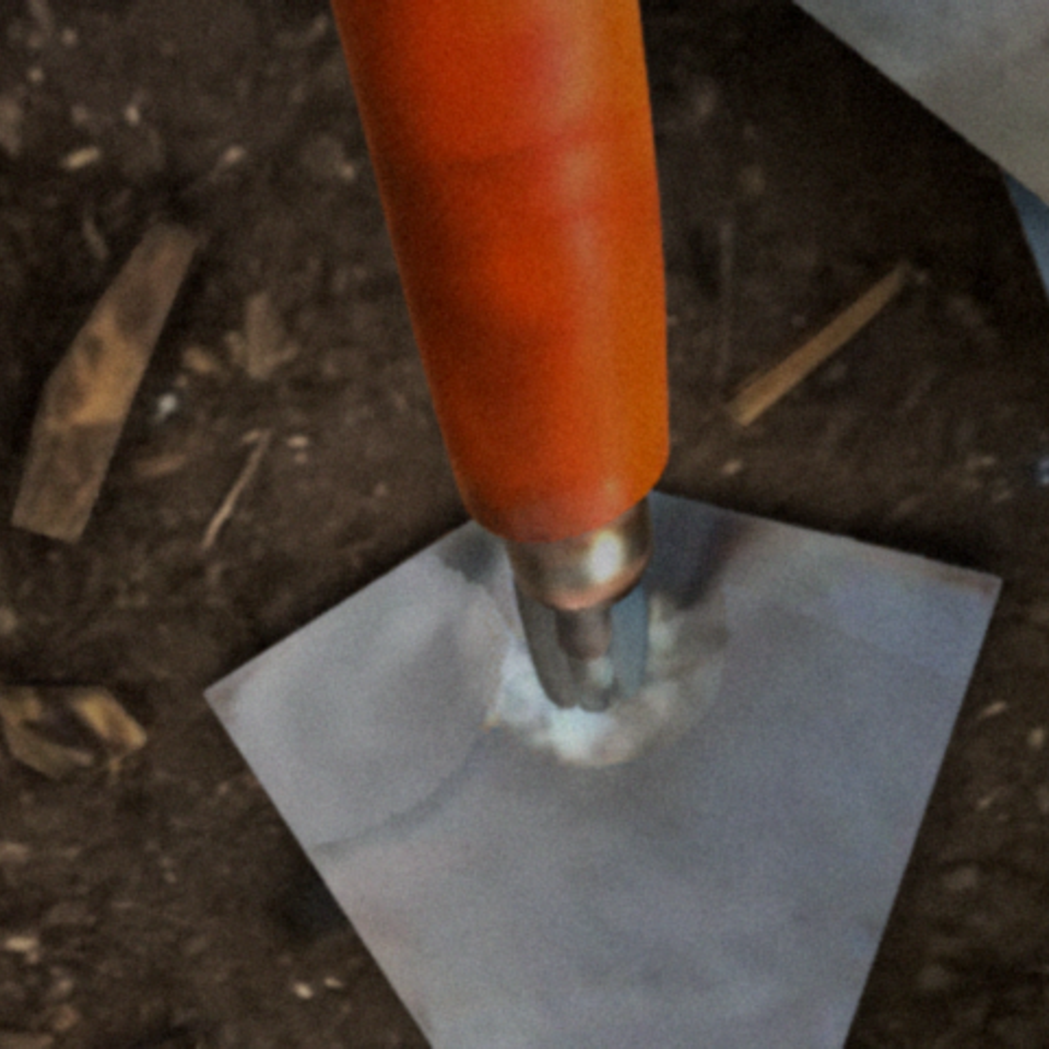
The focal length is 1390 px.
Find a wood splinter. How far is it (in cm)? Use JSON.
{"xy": [897, 276], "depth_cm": 20.3}
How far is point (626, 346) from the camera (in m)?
0.145
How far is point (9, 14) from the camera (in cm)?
20.1
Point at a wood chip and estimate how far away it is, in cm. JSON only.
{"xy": [101, 733], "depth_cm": 24.0}
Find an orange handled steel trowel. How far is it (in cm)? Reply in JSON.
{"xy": [516, 779], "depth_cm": 23.9}
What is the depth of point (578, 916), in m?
0.248
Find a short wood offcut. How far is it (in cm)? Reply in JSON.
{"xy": [64, 409], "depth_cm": 21.2}
